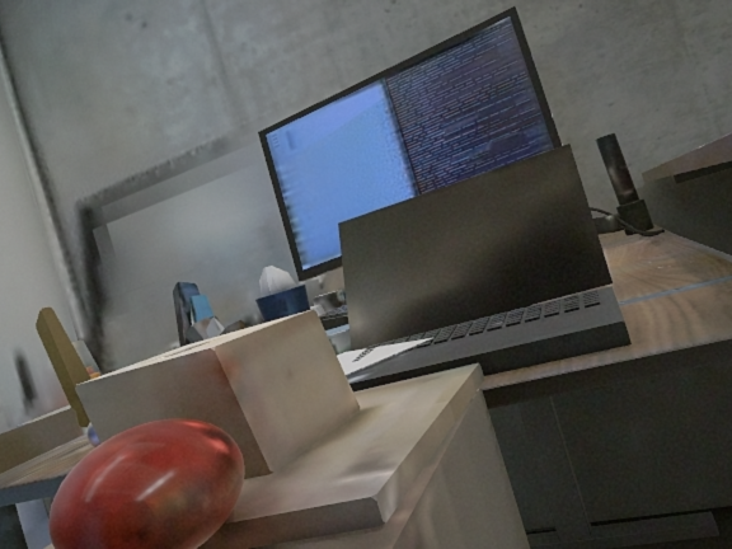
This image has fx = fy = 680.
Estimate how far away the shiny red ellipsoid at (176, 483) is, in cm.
26.4
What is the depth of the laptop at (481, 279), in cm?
68.3
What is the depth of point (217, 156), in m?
2.205
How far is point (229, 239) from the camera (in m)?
2.218
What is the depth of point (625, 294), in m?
0.653
